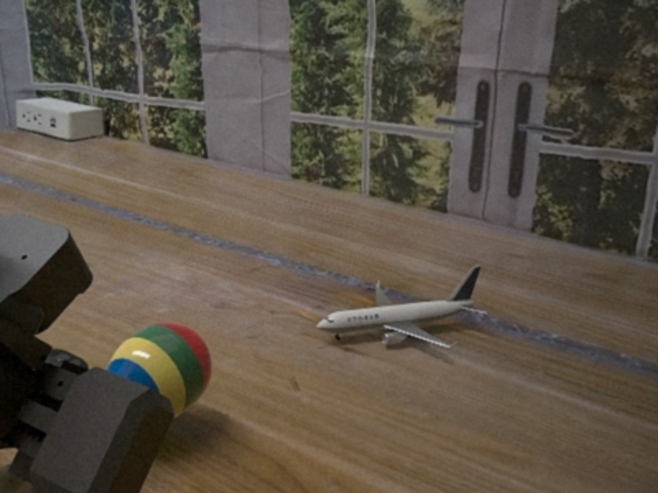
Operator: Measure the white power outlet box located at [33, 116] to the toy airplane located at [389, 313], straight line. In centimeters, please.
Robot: ~85.6 centimeters
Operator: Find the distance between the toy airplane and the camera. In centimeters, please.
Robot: ~64.2 centimeters
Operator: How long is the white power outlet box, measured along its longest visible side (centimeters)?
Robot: ~15.3 centimeters
